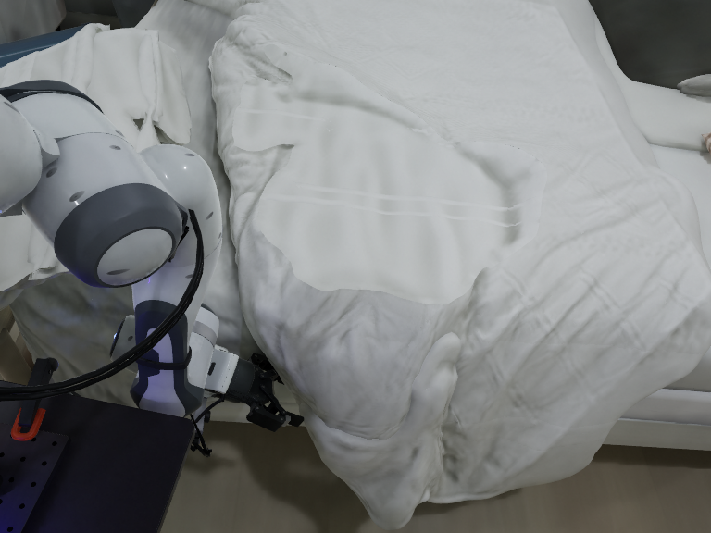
> What's the as-the-crow-flies distance from the surface at (x=520, y=367) to the surface at (x=594, y=486)?
0.77 m
> Which one is farther, camera-wise: the surface at (x=520, y=367) or the surface at (x=594, y=486)?
the surface at (x=594, y=486)
> Does the camera see the surface at (x=124, y=426) at a greater distance than the surface at (x=570, y=132)?
no
> Say which is nearer to the lens: the surface at (x=360, y=414) or the white bedding near (x=678, y=115).
the surface at (x=360, y=414)
> Find the depth of the surface at (x=222, y=445).
1.50 m
> Compute the depth of the surface at (x=645, y=157) in camera coordinates.
1.35 m
> Give an estimate of the distance between the surface at (x=570, y=132) and the white bedding near (x=678, y=115).
0.36 m
